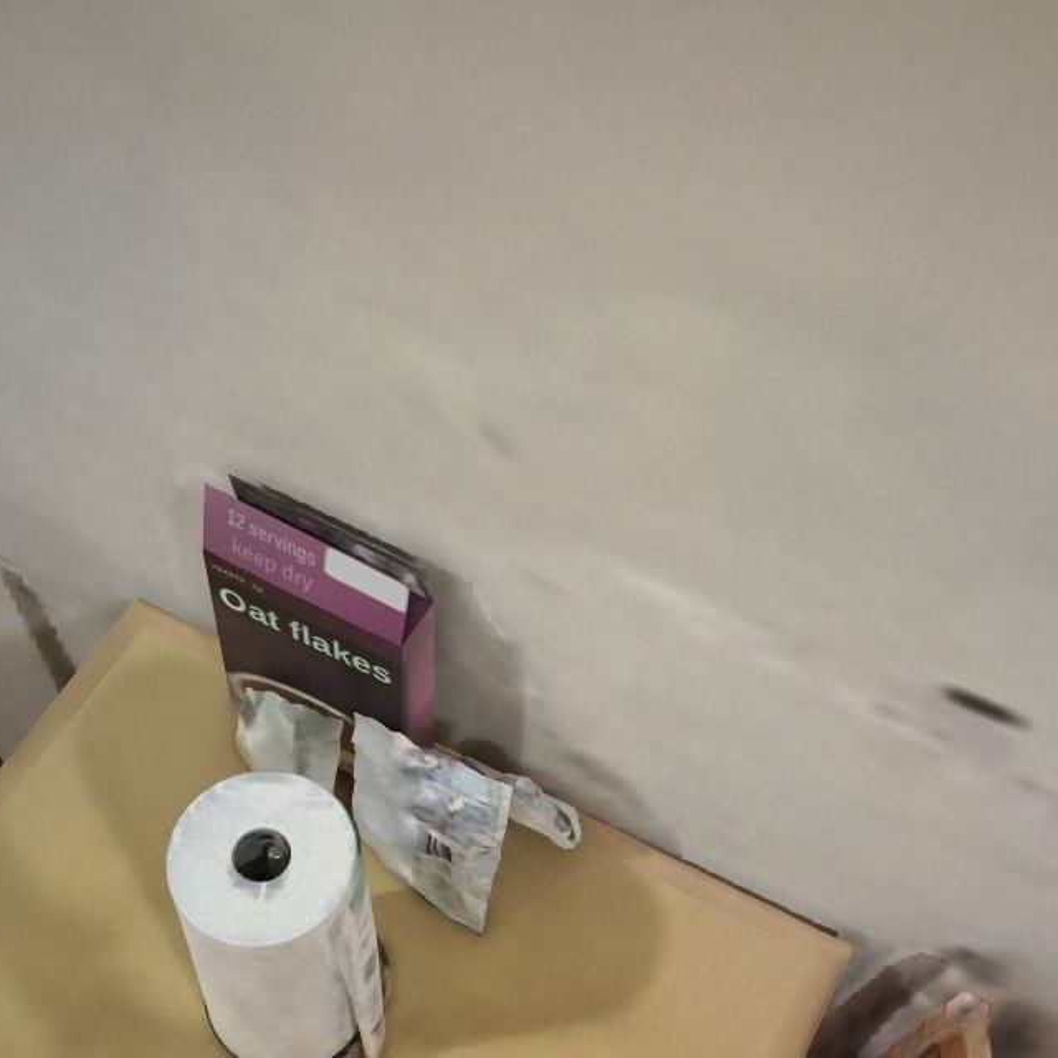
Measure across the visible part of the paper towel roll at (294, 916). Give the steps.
True size: about 14.0 cm
Edges: (185, 935), (371, 904)
Apparent size = sqrt((371 - 185)^2 + (935 - 904)^2) = 189 px
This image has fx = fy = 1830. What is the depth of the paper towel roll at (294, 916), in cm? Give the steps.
Distance from the camera = focal length * true size / apparent size = 1830 * 14.0 / 189 = 135.6 cm
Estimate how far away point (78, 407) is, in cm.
153.5
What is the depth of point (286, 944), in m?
1.300
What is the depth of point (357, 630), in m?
1.458
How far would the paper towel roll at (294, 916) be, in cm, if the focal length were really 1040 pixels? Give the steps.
Distance from the camera = focal length * true size / apparent size = 1040 * 14.0 / 189 = 77.0 cm
